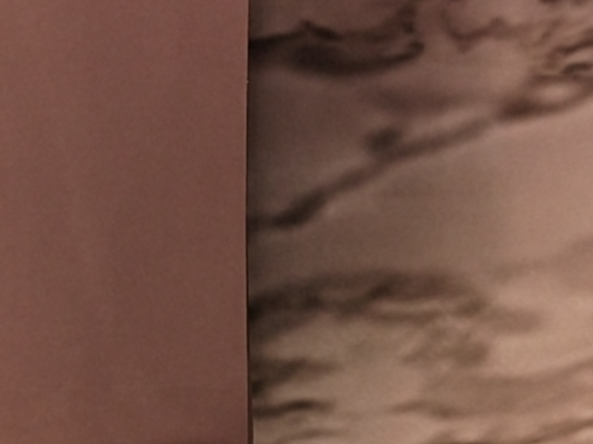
the spot at pixel [262, 262] camera distance:
11.0 cm
distance camera to the spot at pixel [13, 241]:
6.8 cm
the spot at pixel [500, 402] distance to camera:
12.9 cm
the spot at pixel [46, 350] → the spot at pixel [443, 229] length:
5.9 cm
